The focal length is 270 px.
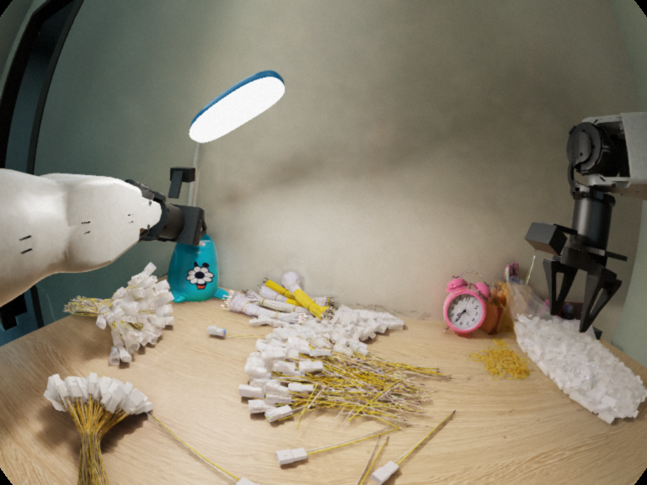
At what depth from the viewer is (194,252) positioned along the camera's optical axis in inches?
19.18

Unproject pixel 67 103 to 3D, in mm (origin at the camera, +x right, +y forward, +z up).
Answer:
(-936, 582, 511)

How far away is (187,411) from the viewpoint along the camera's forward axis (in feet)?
0.728

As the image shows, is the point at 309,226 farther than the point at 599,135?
Yes

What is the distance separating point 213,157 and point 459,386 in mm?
648

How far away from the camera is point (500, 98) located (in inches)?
19.04

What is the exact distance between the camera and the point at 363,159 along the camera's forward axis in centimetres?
53.8

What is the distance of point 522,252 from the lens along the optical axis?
1.737ft

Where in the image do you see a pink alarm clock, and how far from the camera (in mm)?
[465, 302], 488 mm

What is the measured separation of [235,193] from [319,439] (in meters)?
0.502

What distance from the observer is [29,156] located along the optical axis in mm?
623

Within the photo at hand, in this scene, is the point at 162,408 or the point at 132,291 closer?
the point at 162,408

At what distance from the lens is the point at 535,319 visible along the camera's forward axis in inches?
17.31

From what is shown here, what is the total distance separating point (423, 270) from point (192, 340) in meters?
0.467

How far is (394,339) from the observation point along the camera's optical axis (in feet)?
1.514

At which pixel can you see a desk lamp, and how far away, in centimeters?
[258,93], 30.2 centimeters

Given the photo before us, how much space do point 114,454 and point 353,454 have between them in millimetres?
223

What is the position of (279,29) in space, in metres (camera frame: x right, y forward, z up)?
(-0.106, 0.507, 0.510)
